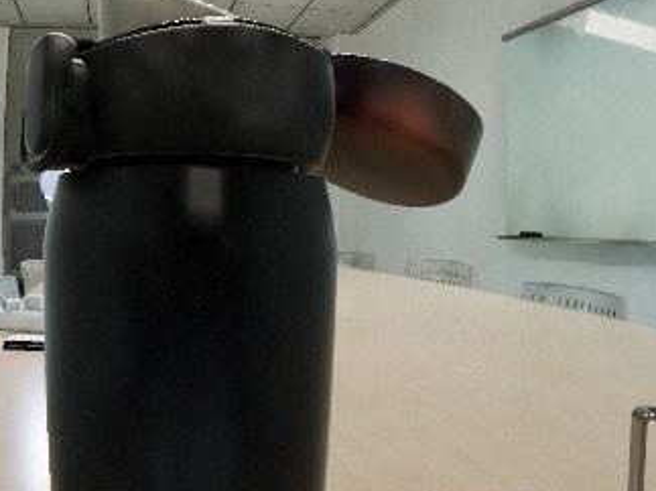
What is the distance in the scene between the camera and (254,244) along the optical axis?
118mm

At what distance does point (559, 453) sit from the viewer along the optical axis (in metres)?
0.51

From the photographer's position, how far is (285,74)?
0.404ft

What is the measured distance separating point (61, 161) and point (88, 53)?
0.84 inches

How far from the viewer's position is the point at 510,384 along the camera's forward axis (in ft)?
2.52

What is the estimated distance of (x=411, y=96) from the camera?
0.16m

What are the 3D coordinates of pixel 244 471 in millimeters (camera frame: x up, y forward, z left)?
(-42, 118, 15)

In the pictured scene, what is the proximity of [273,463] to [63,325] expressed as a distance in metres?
0.05

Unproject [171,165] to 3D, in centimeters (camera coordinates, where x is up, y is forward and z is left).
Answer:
(1.5, 11.6, 2.8)

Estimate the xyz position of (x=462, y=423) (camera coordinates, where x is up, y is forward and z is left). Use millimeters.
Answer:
(-161, 595, -127)

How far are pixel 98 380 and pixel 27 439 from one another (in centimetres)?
42.4

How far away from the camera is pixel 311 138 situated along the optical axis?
132mm

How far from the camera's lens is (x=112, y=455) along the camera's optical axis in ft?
0.38

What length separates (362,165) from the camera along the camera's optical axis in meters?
0.18

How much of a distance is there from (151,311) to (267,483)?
4.0cm

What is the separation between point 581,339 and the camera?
1156 millimetres

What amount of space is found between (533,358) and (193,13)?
3.005 ft

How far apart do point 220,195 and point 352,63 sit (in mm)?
59
